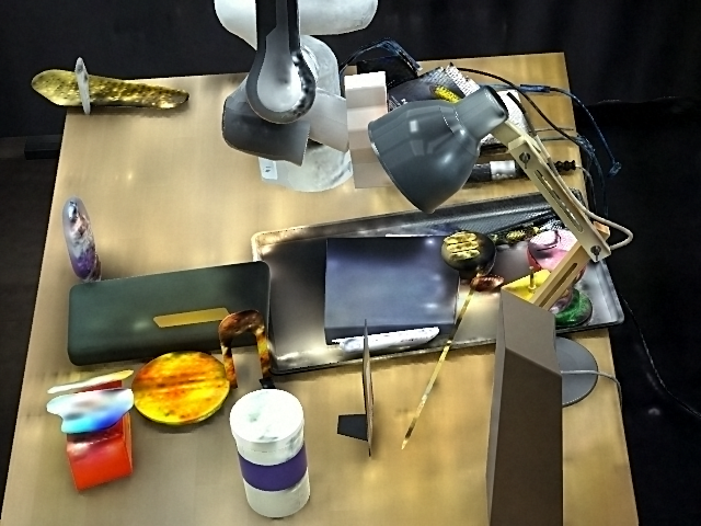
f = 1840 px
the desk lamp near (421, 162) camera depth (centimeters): 238
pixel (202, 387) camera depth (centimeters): 271
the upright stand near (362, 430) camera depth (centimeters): 265
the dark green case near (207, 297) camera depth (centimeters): 282
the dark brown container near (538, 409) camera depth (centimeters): 224
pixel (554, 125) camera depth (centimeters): 312
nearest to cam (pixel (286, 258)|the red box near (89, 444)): red box near (89, 444)
